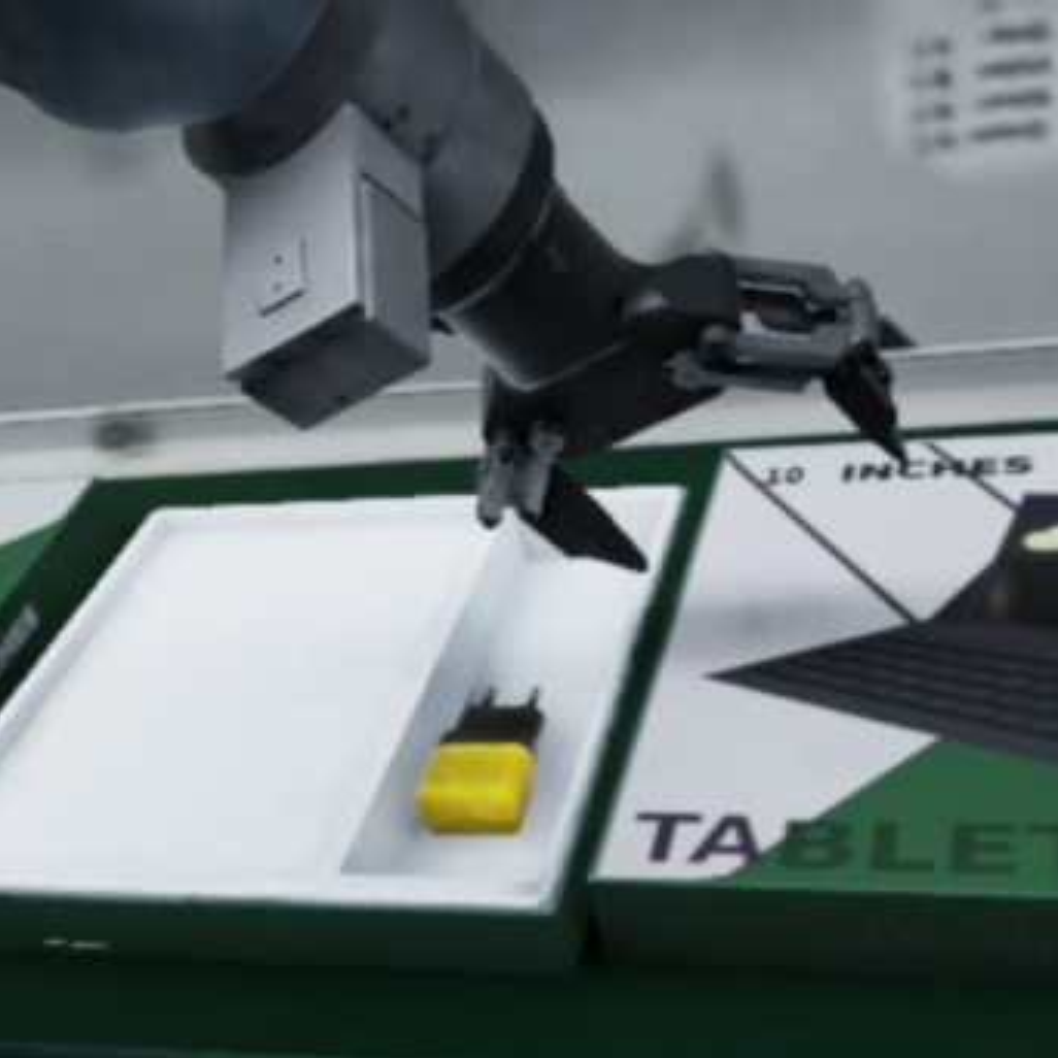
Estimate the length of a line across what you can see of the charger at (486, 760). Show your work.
True size: about 4.0 cm
Opposite edges: (436, 744), (538, 778)
Size in the image = sqrt((538 - 436)^2 + (778 - 744)^2) = 108 px
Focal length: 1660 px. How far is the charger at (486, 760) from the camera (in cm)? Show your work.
Depth = focal length * true size / size in the image = 1660 * 4.0 / 108 = 61.5 cm
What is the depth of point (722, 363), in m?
0.483
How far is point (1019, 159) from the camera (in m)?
0.722
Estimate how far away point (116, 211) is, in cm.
83.4
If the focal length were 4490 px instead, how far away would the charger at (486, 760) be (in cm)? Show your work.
Depth = focal length * true size / size in the image = 4490 * 4.0 / 108 = 166.3 cm
